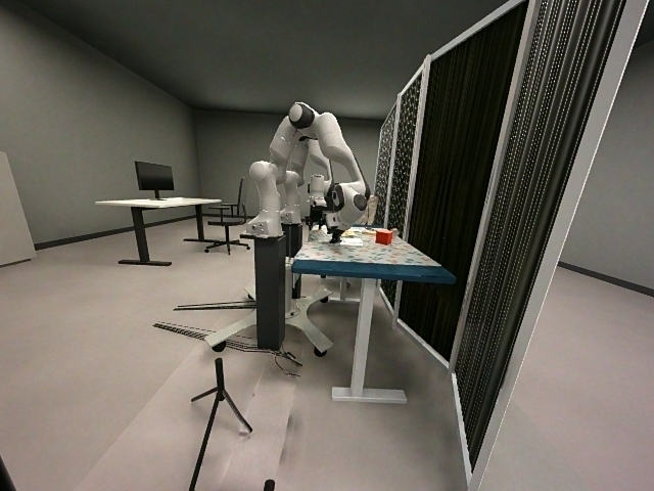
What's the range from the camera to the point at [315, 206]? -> 4.0ft
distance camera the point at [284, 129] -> 3.3ft
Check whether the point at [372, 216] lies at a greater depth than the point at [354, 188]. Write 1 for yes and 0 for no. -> 1
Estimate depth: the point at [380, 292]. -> 6.5ft
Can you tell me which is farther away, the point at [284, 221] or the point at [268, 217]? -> The point at [284, 221]
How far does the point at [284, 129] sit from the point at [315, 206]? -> 1.3ft
